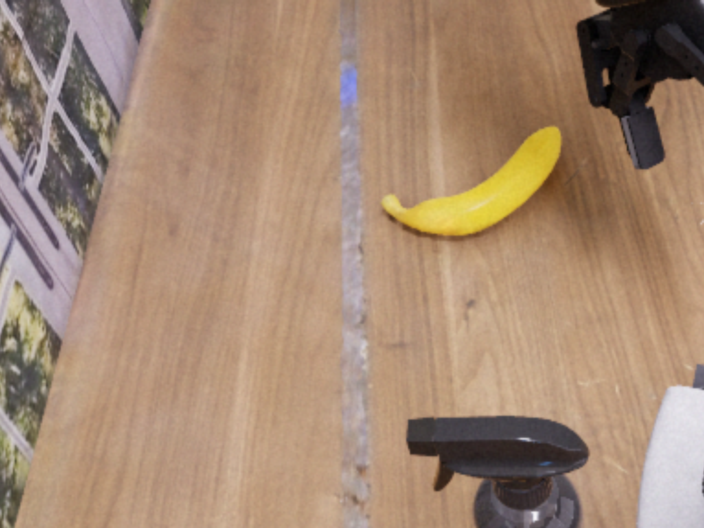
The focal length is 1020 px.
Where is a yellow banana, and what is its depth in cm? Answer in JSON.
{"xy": [484, 197], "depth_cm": 84.6}
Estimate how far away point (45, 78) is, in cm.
97.2
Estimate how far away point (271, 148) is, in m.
1.02
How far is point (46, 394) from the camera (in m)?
0.87
